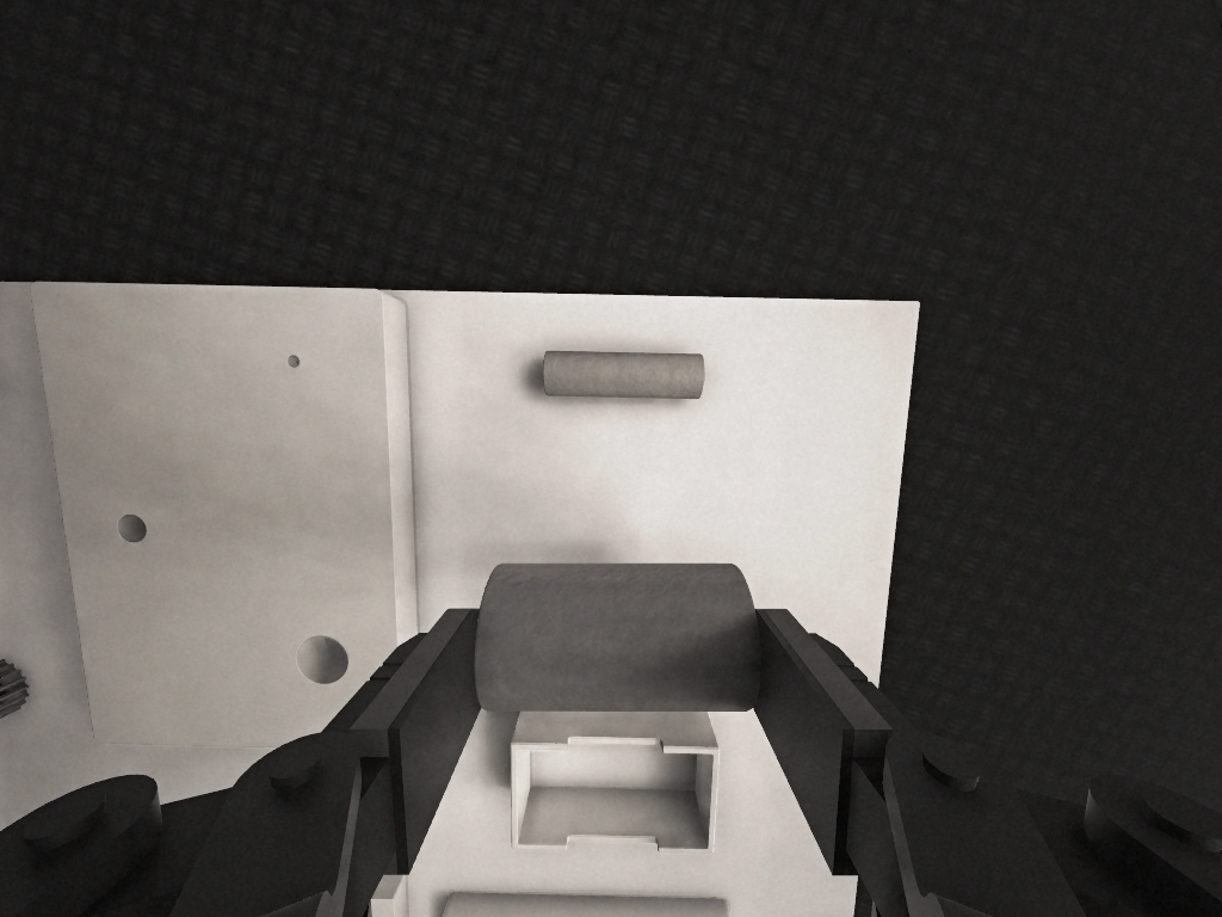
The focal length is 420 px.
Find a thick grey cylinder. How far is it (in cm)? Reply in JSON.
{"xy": [535, 628], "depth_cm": 8.7}
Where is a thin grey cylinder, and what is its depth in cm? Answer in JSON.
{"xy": [623, 377], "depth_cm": 12.6}
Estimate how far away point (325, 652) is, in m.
0.15
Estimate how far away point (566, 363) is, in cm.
12.6
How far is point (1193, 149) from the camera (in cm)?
13.6
